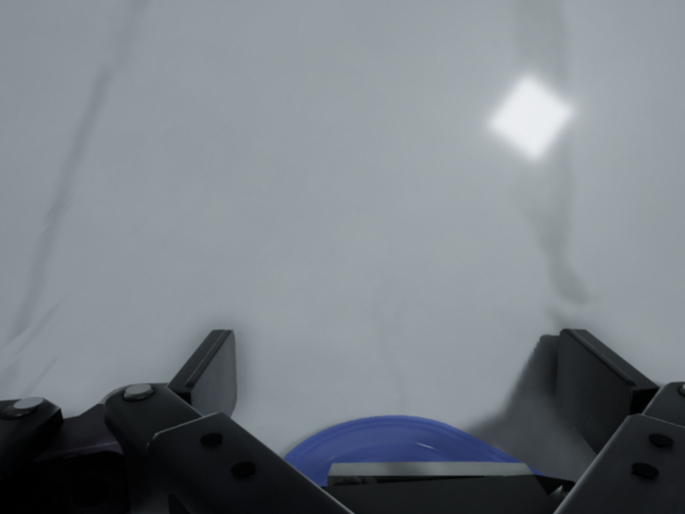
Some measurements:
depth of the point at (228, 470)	7 cm.
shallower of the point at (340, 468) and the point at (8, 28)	The point at (340, 468).
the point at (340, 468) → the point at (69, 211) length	11 cm.
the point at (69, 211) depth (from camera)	15 cm.
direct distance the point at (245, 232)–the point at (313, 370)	4 cm.
